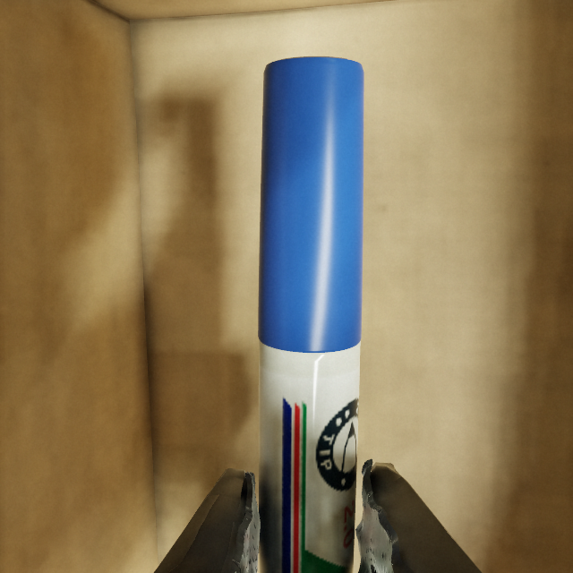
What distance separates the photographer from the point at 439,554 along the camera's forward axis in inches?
2.40

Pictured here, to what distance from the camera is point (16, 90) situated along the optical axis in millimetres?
101

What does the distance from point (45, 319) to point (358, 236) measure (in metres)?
0.065

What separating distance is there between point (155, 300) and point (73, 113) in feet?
0.160

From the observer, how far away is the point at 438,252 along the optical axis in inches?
4.93

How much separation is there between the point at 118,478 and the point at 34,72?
9.0 cm

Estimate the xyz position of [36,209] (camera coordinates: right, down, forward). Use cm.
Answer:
(-4.6, -1.4, 10.6)

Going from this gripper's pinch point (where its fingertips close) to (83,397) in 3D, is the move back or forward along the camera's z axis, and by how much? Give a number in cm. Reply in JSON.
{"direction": "forward", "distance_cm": 3.0}

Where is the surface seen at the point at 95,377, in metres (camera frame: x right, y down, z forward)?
(-0.042, 0.020, 0.126)

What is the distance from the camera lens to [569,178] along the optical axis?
0.116m

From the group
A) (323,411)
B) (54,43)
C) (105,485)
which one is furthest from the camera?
(105,485)

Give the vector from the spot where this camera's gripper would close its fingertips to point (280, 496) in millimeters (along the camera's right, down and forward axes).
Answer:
(-4, -4, -9)

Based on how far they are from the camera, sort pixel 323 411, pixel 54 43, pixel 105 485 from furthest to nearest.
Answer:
pixel 105 485 → pixel 54 43 → pixel 323 411

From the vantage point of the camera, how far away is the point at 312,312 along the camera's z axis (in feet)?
0.254

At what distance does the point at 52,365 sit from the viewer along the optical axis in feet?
0.370

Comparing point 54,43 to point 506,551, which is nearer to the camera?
point 54,43

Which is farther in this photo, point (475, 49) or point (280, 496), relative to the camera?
point (475, 49)

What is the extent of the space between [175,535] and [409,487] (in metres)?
0.097

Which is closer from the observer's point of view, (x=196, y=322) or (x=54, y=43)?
(x=54, y=43)

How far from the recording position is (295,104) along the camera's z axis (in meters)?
0.074

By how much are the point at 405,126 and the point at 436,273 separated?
32 millimetres

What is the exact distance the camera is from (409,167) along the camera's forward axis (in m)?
0.124

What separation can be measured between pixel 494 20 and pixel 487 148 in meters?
0.025

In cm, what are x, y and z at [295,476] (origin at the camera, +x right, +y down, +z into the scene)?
(0.1, 2.7, 8.2)

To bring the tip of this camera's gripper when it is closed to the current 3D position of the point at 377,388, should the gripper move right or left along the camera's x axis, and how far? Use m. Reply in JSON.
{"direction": "right", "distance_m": 0.018}

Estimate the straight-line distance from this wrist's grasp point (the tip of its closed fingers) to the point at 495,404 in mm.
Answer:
56

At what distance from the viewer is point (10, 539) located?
104 millimetres
